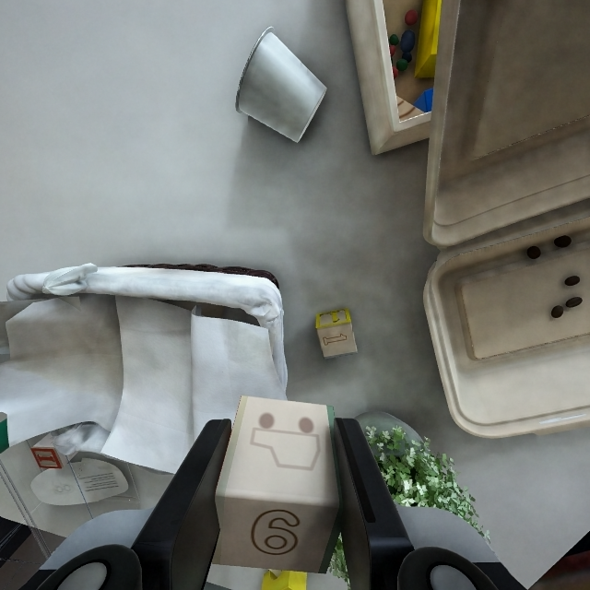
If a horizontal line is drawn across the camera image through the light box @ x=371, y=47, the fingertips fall below it.
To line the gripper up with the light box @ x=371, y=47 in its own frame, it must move 17 centimetres up.
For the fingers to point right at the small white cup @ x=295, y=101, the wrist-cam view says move up.
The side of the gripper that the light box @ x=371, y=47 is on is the right.
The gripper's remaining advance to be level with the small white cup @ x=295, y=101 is 10 centimetres.
